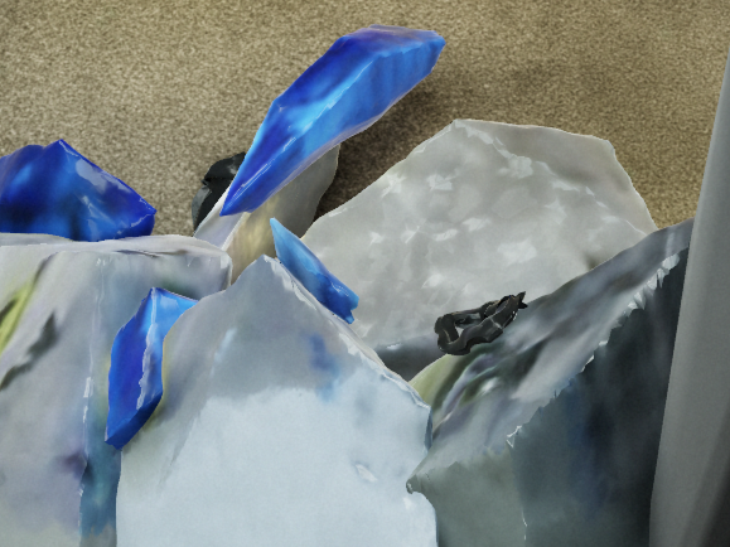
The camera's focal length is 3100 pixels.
Query: Please tell me the depth of the point at (602, 54) as seen from the camera.
a: 0.87 m
b: 1.79 m
Result: b
Query: Give an estimate of the distance between the point at (43, 395) and the crumpled bag at (295, 441).
a: 0.56 m
b: 0.10 m
c: 0.18 m
d: 0.32 m
Result: c
Query: For this image, determine the depth of the point at (622, 174).
a: 0.75 m
b: 1.65 m
Result: b
